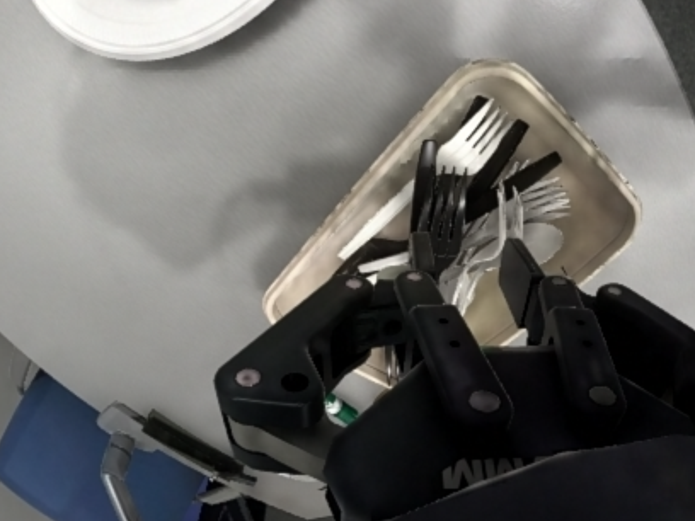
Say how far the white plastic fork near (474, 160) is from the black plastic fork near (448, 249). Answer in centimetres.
5.3 cm.
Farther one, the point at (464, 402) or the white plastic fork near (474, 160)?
The white plastic fork near (474, 160).
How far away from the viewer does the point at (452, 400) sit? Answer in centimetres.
7.5 cm.
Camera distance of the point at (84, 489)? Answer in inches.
29.8 in.
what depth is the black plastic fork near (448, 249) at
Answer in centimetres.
23.6 cm.
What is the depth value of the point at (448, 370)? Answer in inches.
3.2 in.
